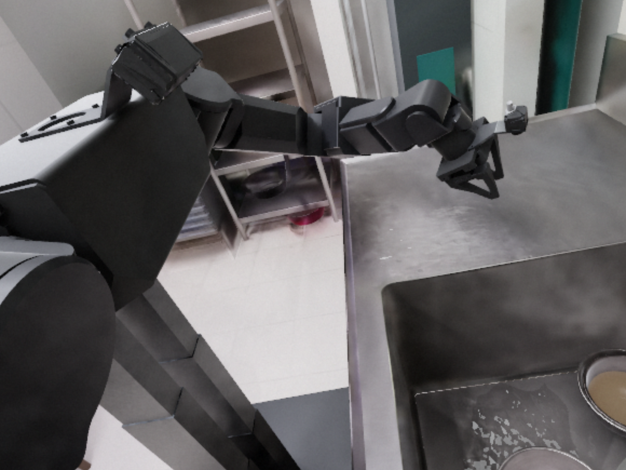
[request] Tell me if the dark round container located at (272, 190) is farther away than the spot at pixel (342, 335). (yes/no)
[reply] yes
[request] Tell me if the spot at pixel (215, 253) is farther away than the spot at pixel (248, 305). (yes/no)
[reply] yes
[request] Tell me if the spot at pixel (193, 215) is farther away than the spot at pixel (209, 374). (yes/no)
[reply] yes
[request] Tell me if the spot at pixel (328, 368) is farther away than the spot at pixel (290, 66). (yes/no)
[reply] no
